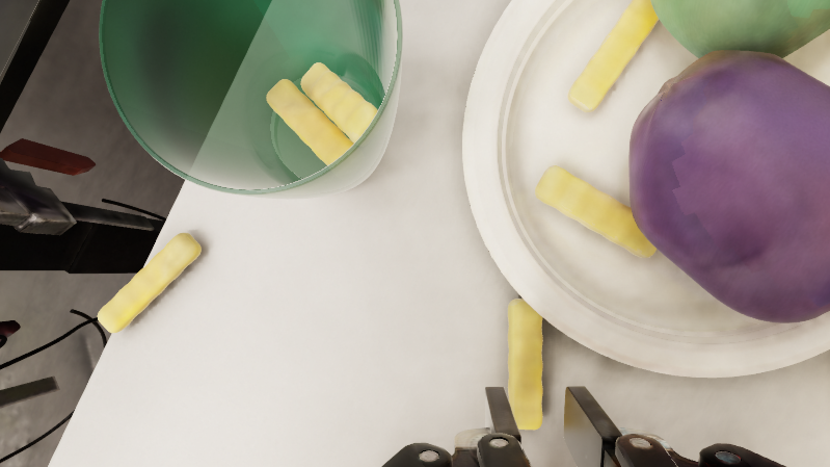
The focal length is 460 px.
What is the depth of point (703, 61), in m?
0.142
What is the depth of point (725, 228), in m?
0.133
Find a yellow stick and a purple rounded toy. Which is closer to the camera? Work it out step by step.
Yellow stick: pixel (153, 276), depth ≈ 19.5 cm
Purple rounded toy: pixel (812, 181), depth ≈ 12.3 cm
Comparison: 12.3 < 19.5
Answer: purple rounded toy
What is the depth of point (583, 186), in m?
0.179
